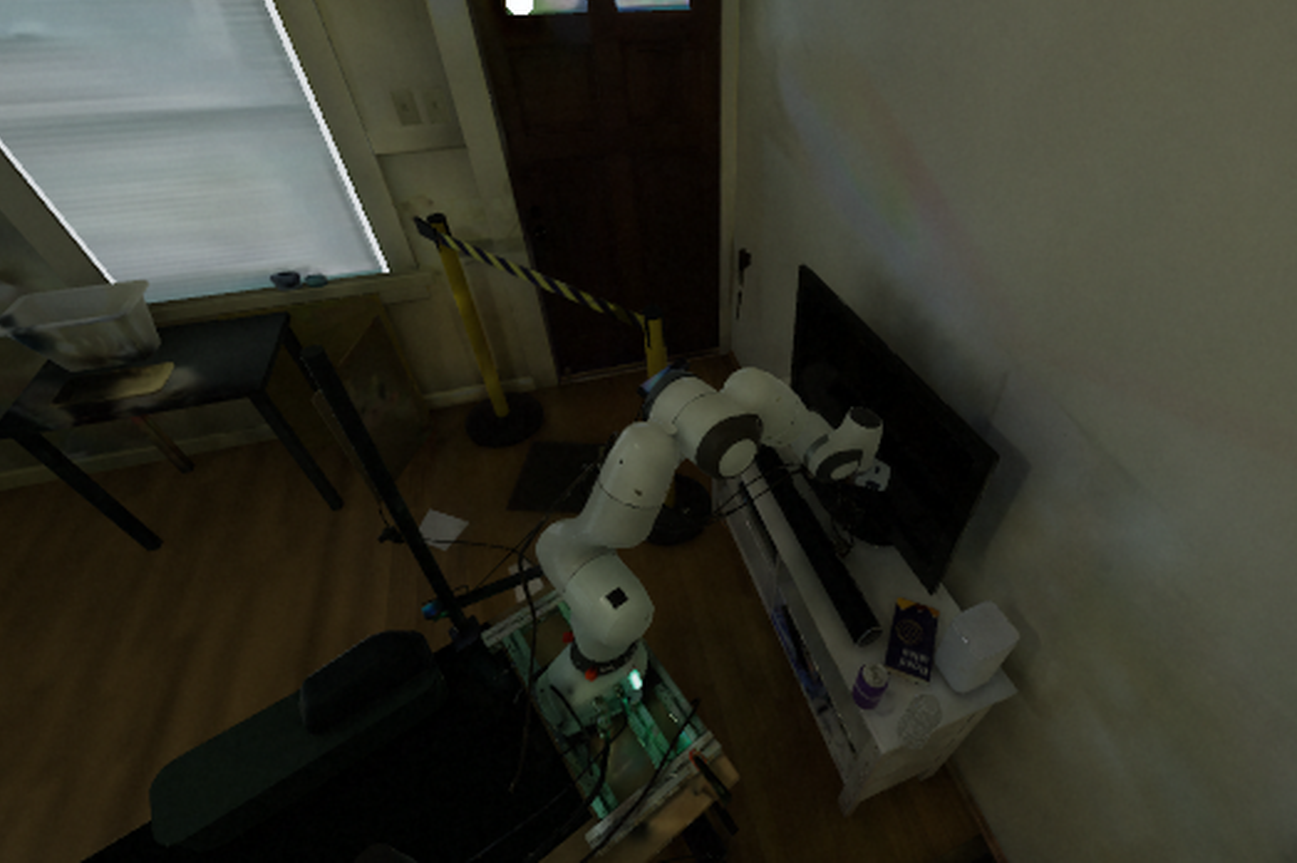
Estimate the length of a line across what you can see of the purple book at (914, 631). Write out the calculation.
Actual span: about 18.6 cm
Endpoints: (905, 679), (920, 605)
Apparent span = sqrt((920 - 905)^2 + (679 - 605)^2) = 76 px
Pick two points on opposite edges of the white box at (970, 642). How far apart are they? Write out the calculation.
Actual span: about 13.0 cm
Endpoints: (950, 627), (999, 665)
Apparent span = sqrt((999 - 950)^2 + (665 - 627)^2) = 62 px
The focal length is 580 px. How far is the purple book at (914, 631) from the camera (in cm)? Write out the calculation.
Distance from the camera = focal length * actual span / apparent span = 580 * 18.6 / 76 = 141.9 cm
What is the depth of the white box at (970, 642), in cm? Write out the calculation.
Distance from the camera = focal length * actual span / apparent span = 580 * 13.0 / 62 = 121.6 cm
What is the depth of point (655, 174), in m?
2.505
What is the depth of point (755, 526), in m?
2.022
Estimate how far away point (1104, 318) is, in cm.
98.8
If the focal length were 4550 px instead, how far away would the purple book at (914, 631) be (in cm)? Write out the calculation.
Distance from the camera = focal length * actual span / apparent span = 4550 * 18.6 / 76 = 1113.6 cm
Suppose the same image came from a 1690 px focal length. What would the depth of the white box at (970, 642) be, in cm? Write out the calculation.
Distance from the camera = focal length * actual span / apparent span = 1690 * 13.0 / 62 = 354.4 cm
